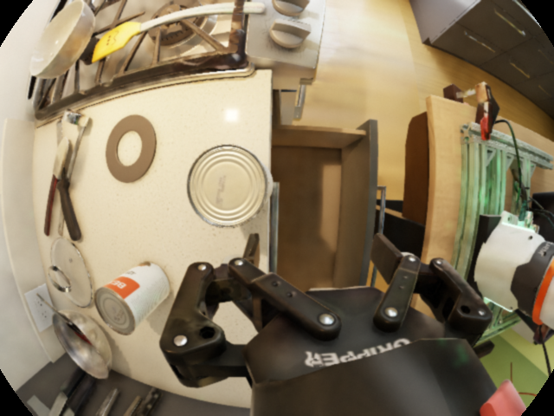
### For my lab report, what is the width of the food can @ (223, 200), in centimetres?
7.6 centimetres

### For this image, determine the depth of the dark handled utensil @ (65, 197). (in centimetres)
29.7 centimetres

### what depth is the metal mixing bowl @ (86, 354) at
(in centimetres)
33.1 centimetres

### Is the utensil @ (62, 146) farther from the camera than the spatula @ (117, 34), or is it the other way around?
the utensil

### Distance of the dark handled utensil @ (65, 197) relative to the metal mixing bowl @ (86, 354), in centimetres?
41.2 centimetres

